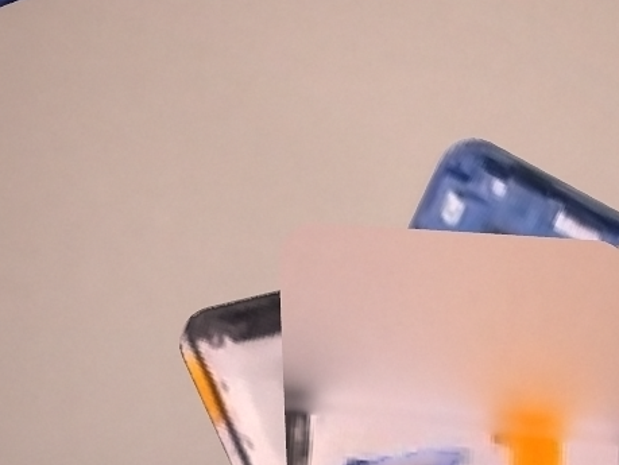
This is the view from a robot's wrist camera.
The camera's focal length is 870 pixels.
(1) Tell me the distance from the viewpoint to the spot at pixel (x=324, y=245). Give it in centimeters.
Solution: 19.7 centimeters
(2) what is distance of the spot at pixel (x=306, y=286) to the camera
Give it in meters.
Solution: 0.196 meters
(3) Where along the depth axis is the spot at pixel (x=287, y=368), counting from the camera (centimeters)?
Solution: 19.3 centimeters
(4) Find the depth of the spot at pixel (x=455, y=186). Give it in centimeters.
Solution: 21.1 centimeters
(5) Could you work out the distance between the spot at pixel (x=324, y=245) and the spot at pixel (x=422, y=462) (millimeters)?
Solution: 53 millimeters
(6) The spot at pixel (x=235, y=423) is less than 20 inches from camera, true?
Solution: yes
